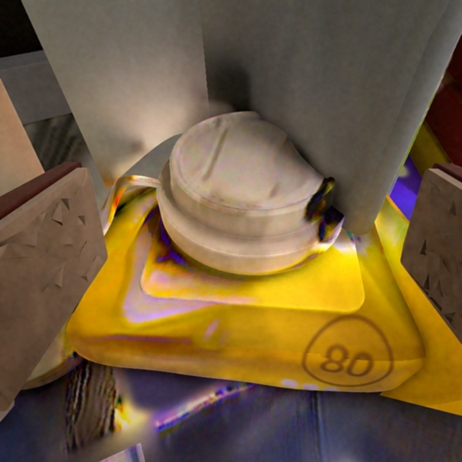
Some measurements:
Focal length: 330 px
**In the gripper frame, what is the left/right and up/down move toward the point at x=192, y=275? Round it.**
left: 2 cm, down: 5 cm

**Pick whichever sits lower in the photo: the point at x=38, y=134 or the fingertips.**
the fingertips

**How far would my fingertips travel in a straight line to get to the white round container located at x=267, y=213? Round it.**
5 cm

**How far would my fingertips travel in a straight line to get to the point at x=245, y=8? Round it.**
11 cm

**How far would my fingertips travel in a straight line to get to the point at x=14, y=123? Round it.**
8 cm

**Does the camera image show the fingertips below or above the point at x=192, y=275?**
above

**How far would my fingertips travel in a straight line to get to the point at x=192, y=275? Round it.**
8 cm

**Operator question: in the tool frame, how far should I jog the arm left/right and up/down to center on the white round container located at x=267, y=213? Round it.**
right: 1 cm, down: 2 cm

